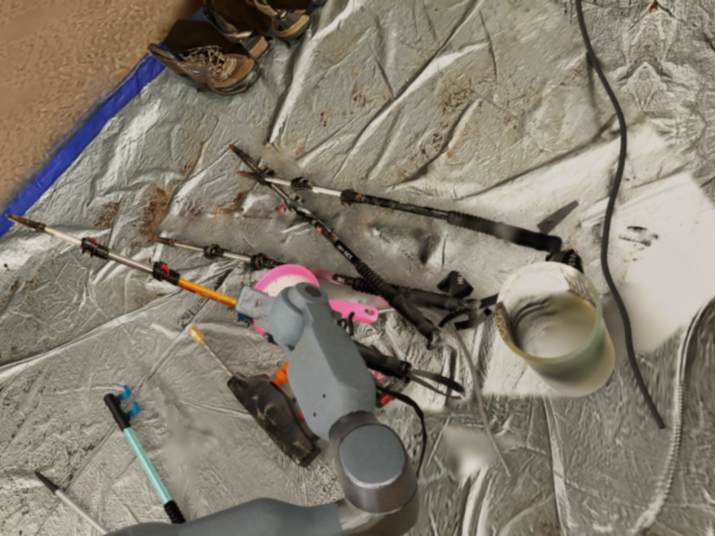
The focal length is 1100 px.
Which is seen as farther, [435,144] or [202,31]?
[202,31]

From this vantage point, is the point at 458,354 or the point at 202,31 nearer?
the point at 458,354

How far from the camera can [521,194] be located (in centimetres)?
215.0

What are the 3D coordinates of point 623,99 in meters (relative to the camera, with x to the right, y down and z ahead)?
(0.518, -0.330, 2.149)

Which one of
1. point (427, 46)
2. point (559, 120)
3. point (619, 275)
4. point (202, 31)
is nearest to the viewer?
point (619, 275)

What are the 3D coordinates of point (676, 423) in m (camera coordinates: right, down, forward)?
(0.546, 0.267, 1.886)

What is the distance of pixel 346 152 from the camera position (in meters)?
2.330

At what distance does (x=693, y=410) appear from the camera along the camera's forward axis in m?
1.884

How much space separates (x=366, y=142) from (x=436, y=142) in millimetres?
155

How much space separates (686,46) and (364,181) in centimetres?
69.1

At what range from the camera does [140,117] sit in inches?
101.04

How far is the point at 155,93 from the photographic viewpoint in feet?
8.458

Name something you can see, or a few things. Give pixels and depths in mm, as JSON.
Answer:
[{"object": "orange hiking pole", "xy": [166, 274], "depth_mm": 1914}, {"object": "black hiking pole", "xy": [525, 234], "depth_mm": 2077}, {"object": "black spray gun", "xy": [291, 431], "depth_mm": 2088}, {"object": "plastic container", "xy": [558, 313], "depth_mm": 1991}, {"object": "brown laced boot", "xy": [237, 75], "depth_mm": 2461}]

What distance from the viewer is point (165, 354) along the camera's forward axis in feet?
7.552

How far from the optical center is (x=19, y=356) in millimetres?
2432

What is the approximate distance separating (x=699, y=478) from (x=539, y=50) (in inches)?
36.26

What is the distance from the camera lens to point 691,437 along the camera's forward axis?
1869 mm

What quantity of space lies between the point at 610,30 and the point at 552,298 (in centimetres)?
62.1
